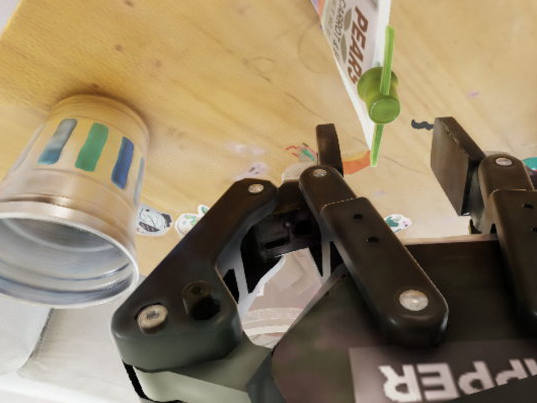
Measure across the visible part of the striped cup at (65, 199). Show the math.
Actual size ≈ 14.5 cm
Opposite edges: (57, 308), (74, 93)
Apparent size = √((74 − 57)² + (308 − 93)²) = 216 px
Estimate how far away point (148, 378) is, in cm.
8.0
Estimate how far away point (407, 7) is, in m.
0.271
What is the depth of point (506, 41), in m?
0.293
